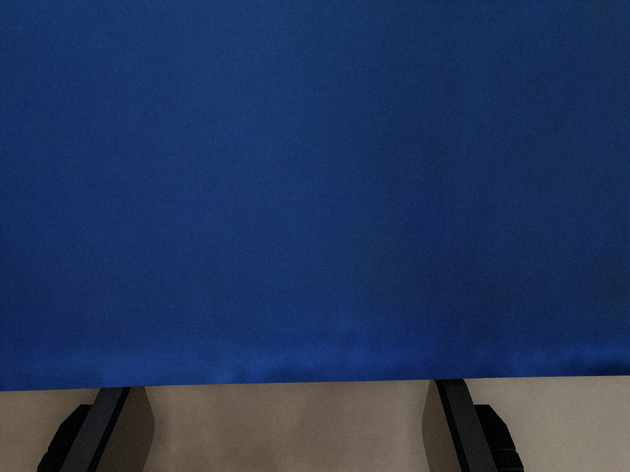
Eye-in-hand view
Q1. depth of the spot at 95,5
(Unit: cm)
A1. 7.6

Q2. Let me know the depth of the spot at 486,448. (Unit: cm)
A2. 8.6

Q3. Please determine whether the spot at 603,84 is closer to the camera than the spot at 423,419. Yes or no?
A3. yes

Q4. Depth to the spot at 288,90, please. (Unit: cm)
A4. 8.1

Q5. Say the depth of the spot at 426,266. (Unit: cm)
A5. 8.5

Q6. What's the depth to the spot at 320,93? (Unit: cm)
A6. 8.1

